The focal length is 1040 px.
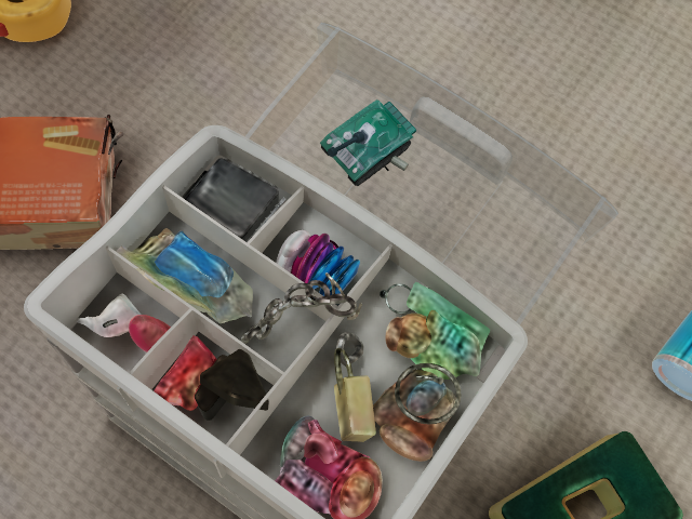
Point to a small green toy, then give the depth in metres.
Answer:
(371, 127), 0.641 metres

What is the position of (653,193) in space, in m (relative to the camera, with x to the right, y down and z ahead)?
(0.241, -0.052, 0.816)

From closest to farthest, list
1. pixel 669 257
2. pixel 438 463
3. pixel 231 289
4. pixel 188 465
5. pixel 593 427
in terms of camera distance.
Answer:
1. pixel 438 463
2. pixel 231 289
3. pixel 188 465
4. pixel 593 427
5. pixel 669 257

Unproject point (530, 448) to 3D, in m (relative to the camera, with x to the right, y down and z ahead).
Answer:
(0.131, 0.134, 0.741)

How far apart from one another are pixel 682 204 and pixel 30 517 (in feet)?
1.754

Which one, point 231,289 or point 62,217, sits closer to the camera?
point 231,289

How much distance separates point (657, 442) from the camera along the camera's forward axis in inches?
29.35

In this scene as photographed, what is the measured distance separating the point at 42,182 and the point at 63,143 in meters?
0.033

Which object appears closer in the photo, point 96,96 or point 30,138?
point 30,138

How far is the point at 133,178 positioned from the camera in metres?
0.796

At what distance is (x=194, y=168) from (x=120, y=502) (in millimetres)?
264

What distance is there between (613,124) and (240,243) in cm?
40.5

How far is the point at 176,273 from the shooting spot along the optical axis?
1.796 feet

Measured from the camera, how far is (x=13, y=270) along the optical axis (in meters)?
0.769

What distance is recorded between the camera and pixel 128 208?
54.4 cm

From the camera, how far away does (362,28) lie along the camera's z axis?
85.6 centimetres

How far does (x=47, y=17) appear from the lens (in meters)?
0.809

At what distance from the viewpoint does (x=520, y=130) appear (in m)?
0.830
